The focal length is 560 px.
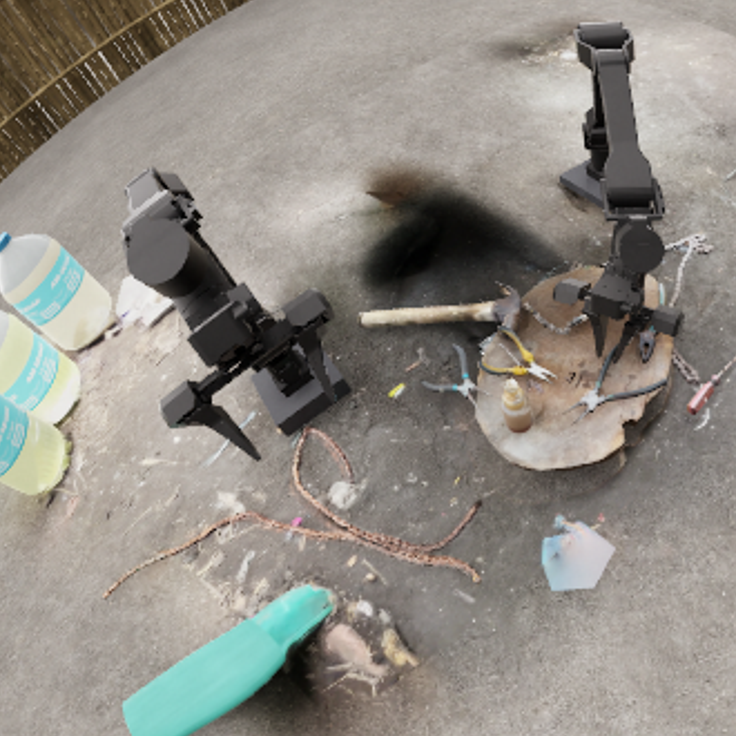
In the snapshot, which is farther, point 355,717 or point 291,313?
point 355,717

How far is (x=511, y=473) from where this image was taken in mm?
797

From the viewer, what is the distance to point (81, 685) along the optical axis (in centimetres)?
85.5

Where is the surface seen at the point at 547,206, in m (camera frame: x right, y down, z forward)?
(0.356, -0.339, 1.070)

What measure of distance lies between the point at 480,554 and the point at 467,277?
1.659 feet

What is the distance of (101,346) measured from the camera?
1337mm

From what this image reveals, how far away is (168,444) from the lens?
1075mm

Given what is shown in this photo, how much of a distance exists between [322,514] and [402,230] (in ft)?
1.987

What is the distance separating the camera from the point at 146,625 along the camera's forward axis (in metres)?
0.888

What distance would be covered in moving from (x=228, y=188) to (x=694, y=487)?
1.389 metres

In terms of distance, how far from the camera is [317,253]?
3.976ft

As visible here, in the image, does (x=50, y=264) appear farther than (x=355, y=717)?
Yes

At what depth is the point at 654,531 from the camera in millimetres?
657

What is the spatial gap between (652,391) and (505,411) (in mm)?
222

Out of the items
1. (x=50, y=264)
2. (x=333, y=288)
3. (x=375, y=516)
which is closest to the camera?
(x=375, y=516)

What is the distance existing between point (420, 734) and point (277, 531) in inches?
15.88

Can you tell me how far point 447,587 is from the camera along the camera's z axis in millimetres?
748

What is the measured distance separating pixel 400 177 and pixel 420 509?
799 mm

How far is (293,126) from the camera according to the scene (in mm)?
1616

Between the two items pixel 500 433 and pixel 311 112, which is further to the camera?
pixel 311 112

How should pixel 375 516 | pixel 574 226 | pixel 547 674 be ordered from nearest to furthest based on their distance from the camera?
1. pixel 547 674
2. pixel 375 516
3. pixel 574 226

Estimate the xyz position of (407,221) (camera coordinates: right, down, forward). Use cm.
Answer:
(7.8, -31.2, 116.1)

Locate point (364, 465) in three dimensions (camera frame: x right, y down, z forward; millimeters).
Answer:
(-6, 158, 900)
